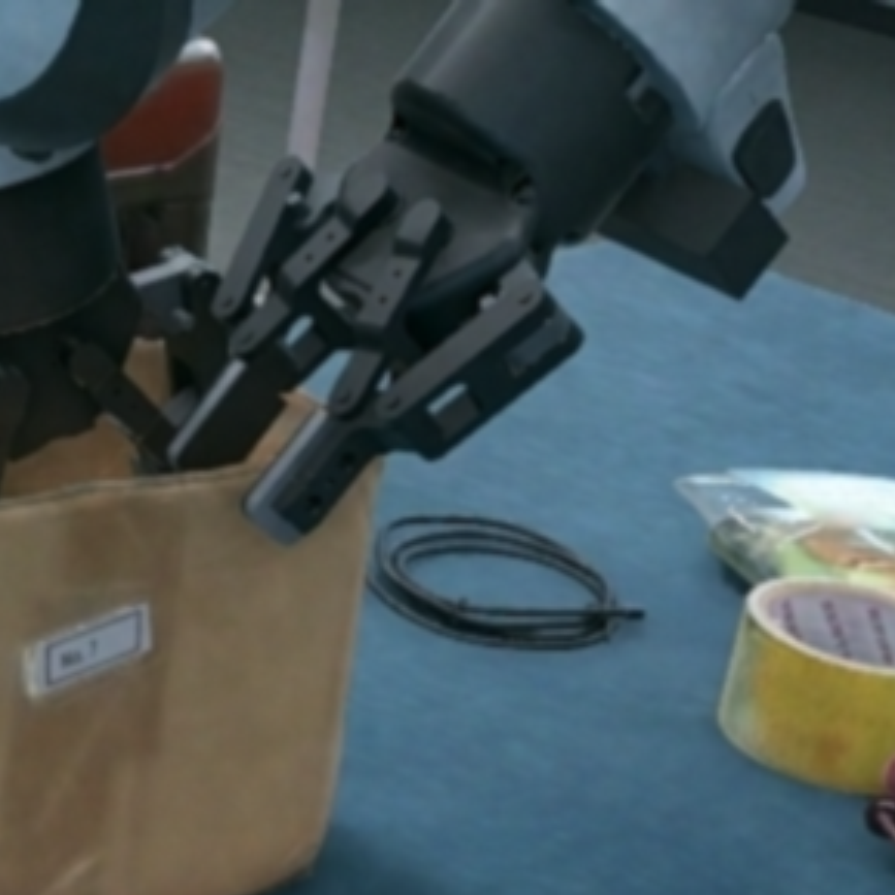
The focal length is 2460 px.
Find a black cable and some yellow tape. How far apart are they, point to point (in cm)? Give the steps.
Black cable: pixel (453, 611), depth ≈ 103.8 cm
Yellow tape: pixel (822, 689), depth ≈ 94.8 cm
Gap across the image ≈ 14.1 cm
Depth gap = 103.8 - 94.8 = 9.0 cm
Total distance = √(gap across the image² + depth gap²) = √(14.1² + 9.0²) = 16.7 cm
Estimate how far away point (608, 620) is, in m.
1.060
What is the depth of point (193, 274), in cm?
78.8
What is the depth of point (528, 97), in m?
0.703
